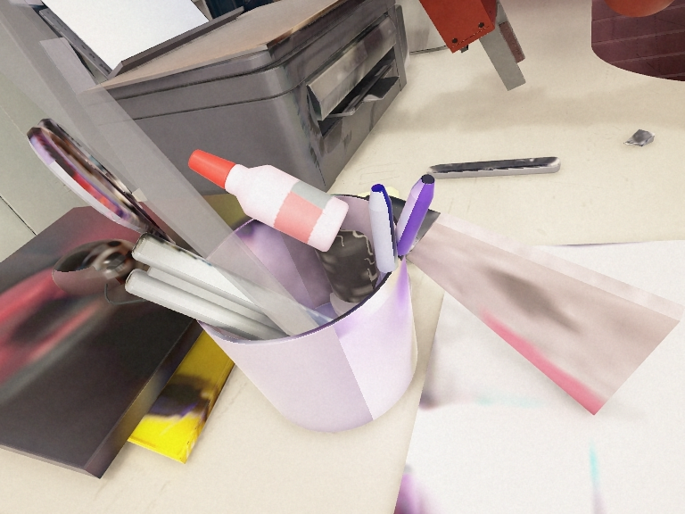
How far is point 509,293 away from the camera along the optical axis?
0.559 feet

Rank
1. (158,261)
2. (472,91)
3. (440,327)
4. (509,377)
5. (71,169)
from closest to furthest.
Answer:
(71,169)
(158,261)
(509,377)
(440,327)
(472,91)

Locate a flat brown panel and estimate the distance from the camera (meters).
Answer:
(235, 37), 0.451 meters

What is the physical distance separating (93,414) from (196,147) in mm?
306

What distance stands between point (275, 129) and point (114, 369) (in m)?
0.258

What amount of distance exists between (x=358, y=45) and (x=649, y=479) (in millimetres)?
493

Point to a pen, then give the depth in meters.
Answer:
(420, 197), 0.145 meters

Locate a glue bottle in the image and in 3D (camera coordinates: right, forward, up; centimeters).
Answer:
[292, 199], at (-2.8, 21.8, 3.2)

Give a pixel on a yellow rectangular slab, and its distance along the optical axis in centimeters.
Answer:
(175, 430), 24.8 centimeters

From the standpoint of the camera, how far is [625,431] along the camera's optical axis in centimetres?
18.6

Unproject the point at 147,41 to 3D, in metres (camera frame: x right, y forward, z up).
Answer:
(-0.280, 0.557, 0.310)

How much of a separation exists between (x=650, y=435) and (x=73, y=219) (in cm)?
64.2

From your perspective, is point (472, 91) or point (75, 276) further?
point (472, 91)

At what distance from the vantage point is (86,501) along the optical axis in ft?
0.777

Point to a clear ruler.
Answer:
[133,167]

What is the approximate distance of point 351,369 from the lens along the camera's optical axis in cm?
18.8

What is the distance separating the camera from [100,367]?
290 mm

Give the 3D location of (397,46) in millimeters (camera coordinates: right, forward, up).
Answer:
(87, 611, 332)

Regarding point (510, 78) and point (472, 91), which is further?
point (472, 91)

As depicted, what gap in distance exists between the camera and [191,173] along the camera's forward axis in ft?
1.611

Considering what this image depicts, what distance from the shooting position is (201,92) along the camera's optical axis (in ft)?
1.305

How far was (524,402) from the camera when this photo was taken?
0.209 metres
